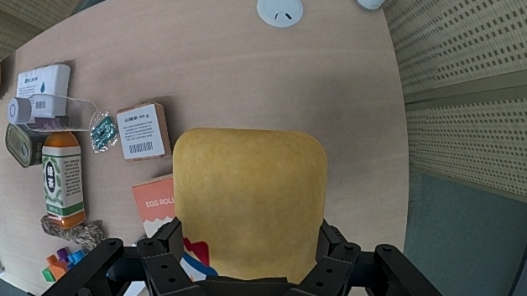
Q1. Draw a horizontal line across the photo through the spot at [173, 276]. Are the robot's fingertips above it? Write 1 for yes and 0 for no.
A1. 1

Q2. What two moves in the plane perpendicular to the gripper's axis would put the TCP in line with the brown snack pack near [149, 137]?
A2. 13.9 centimeters to the left, then 5.5 centimeters up

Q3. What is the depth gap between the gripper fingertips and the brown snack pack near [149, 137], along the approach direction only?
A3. 14.9 centimeters

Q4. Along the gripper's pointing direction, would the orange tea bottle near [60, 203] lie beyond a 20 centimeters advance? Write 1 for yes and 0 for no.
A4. 0

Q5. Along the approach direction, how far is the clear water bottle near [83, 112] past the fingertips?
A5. 14.4 centimeters

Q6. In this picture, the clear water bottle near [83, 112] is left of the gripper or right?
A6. Left

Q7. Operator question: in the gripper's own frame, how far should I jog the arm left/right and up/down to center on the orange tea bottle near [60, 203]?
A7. 31.4 centimeters to the left, then 4.9 centimeters down

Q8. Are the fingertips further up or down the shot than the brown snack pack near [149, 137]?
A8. Down

